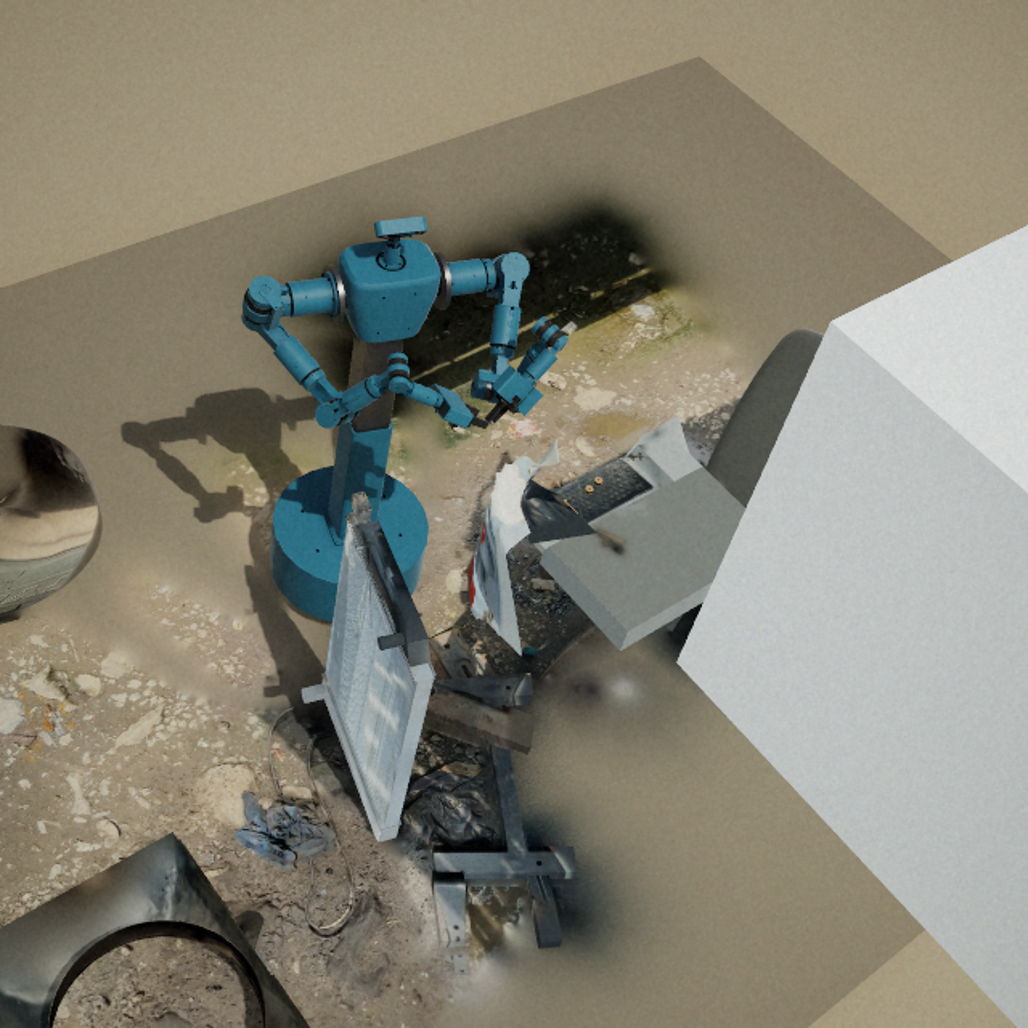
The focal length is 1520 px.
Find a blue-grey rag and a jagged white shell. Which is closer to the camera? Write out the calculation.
Blue-grey rag: at (293, 828), depth ≈ 491.9 cm
Jagged white shell: at (492, 561), depth ≈ 446.2 cm
Compare the depths: 446.2 < 491.9
Closer to the camera: jagged white shell
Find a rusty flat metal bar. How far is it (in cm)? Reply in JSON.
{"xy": [474, 710], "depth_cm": 523.5}
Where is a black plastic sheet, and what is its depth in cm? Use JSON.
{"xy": [453, 803], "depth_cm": 508.6}
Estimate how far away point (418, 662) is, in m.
4.286
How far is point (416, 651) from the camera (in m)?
4.273
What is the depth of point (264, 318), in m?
4.440
